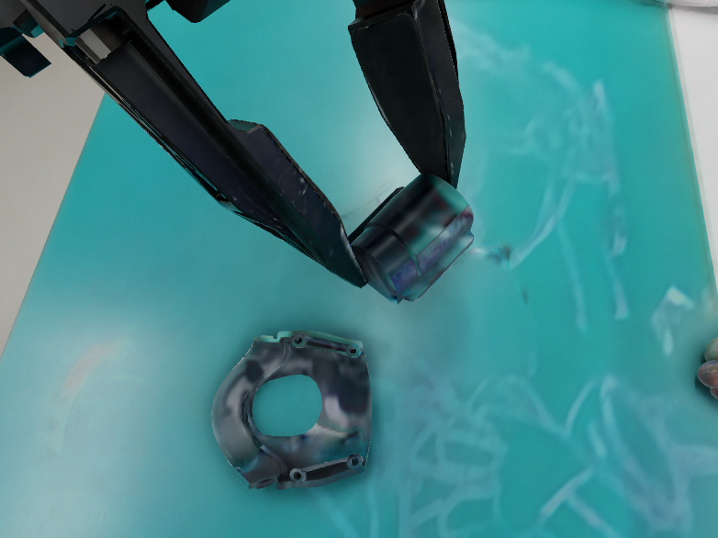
**How far away does the brown bead string at (712, 370) sit from the point where this was shot?**
0.101 meters

**is the black motor barrel at (387, 239) behind pixel (208, 397) depth-wise
True or false?**
False

**Need depth of pixel (323, 5) from the camera.**
0.222 meters

**Which is the closer of the two, pixel (477, 193) or pixel (320, 417)?**
Pixel (320, 417)

**Which is nearer to the camera, would you say: pixel (287, 536) or pixel (667, 166)?**
Pixel (287, 536)

**Need depth of pixel (248, 24) from the camera.**
0.226 meters

**What distance is there between the black motor barrel at (387, 239) and the brown bead string at (712, 370)?**
0.122 meters

